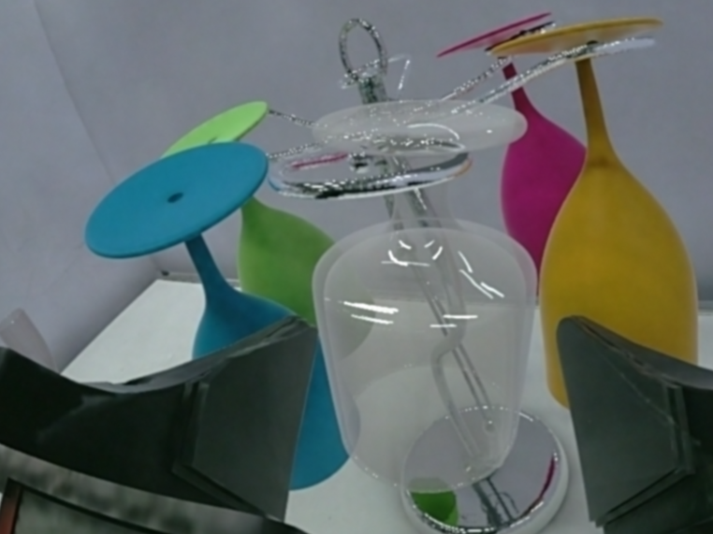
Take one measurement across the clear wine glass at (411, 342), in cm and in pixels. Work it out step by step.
True span ≈ 6.1 cm
Endpoints: (325, 360), (534, 317)
Apparent span = √((534 - 325)² + (360 - 317)²) = 213 px
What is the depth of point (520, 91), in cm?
26.0
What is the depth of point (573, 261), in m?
0.183
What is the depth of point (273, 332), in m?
0.125
